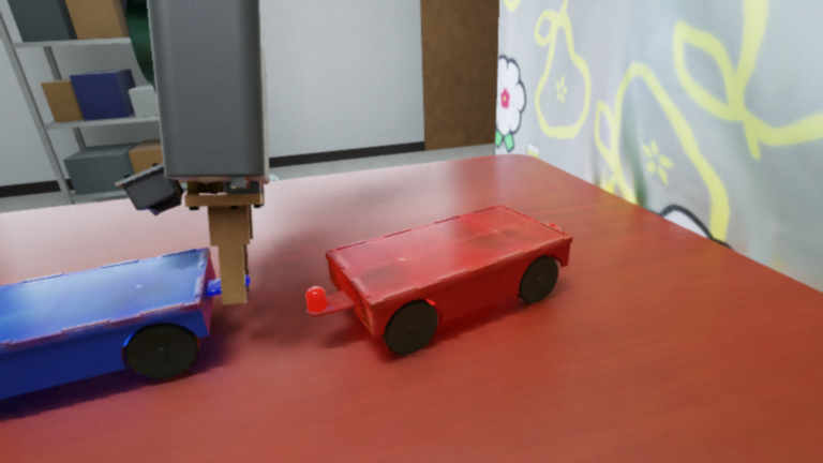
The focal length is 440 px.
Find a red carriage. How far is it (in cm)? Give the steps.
Pixel: (515, 262)
Endpoints: (315, 316), (569, 248)
Size in the image = √((569 - 315)² + (316 - 248)²) = 263 px
Physical size ≈ 17.1 cm
Distance from the camera = focal length · physical size / size in the image = 440 · 17.1 / 263 = 28.6 cm
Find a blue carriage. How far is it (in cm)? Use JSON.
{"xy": [54, 315], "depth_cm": 23.3}
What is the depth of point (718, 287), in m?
0.311
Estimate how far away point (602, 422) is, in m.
0.210
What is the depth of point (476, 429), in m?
0.210
